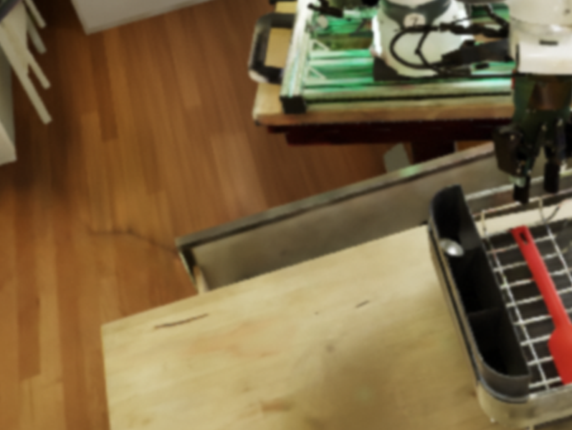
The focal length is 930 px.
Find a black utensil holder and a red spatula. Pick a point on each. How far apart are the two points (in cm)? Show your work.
Black utensil holder: at (470, 310), depth ~ 124.3 cm
Red spatula: at (571, 348), depth ~ 117.8 cm
Difference in the image plane ~ 12.5 cm
Depth difference = 124.3 - 117.8 = 6.5 cm
Distance = sqrt(difference in the image plane**2 + depth difference**2) = sqrt(12.5**2 + 6.5**2) = 14.1 cm
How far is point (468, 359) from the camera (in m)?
1.127
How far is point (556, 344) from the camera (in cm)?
118.6
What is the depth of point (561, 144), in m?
1.126
